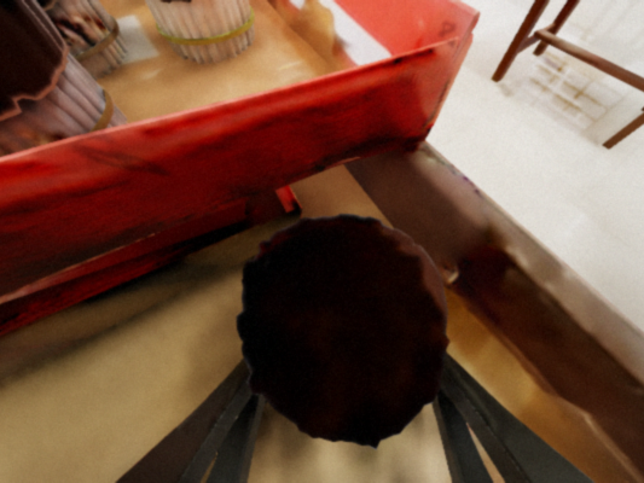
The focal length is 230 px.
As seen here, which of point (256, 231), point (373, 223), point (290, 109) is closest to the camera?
point (290, 109)

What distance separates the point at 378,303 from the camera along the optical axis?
6.7 centimetres

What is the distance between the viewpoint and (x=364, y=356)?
0.062 m

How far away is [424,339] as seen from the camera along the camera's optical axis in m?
0.062

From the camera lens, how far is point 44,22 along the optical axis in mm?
72

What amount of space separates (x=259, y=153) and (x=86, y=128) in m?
0.066

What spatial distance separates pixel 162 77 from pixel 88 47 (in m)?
0.028

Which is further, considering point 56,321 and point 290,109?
point 56,321

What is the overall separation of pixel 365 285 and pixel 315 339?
2.1cm

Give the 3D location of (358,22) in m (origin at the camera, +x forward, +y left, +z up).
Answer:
(0.100, -0.017, 0.096)

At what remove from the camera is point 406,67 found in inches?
2.35

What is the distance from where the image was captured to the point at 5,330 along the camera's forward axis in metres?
0.121

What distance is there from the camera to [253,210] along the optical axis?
0.450 feet

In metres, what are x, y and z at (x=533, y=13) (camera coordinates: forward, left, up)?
(0.990, -0.995, 1.064)

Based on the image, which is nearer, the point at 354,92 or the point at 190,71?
the point at 354,92

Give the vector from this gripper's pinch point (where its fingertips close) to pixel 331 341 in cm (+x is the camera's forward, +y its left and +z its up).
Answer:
(-2.9, 0.8, 1.9)

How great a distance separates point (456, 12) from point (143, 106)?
0.126m

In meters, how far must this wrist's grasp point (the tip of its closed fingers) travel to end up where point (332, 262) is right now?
0.045

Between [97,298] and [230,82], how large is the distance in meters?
0.107

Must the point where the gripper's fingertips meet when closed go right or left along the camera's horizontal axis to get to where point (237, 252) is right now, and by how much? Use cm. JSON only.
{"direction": "left", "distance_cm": 5.1}

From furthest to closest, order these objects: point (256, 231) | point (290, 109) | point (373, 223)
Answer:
point (256, 231) → point (373, 223) → point (290, 109)

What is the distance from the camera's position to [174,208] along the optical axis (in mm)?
69

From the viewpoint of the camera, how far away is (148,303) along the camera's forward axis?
0.377ft

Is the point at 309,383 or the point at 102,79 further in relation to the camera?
the point at 102,79

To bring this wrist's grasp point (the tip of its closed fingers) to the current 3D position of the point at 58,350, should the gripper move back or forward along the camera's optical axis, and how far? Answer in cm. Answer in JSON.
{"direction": "forward", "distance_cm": 1.8}

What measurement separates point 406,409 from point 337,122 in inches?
3.13

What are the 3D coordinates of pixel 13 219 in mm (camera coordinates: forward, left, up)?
(53, 61, 4)
